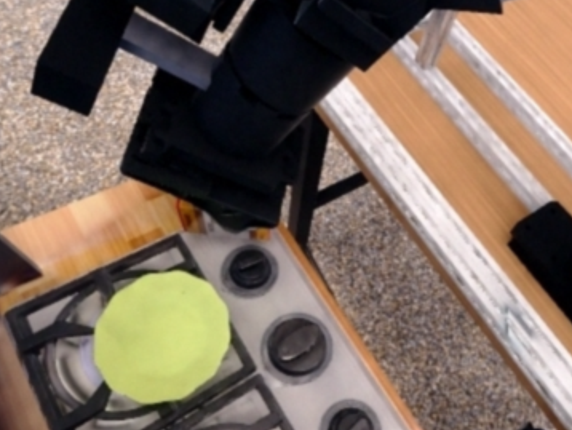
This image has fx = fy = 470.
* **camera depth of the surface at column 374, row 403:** 37.5 cm
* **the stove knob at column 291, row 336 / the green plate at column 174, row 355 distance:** 8.6 cm
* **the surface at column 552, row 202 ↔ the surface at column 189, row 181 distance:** 37.1 cm
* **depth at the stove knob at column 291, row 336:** 37.8 cm
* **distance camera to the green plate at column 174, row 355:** 36.9 cm
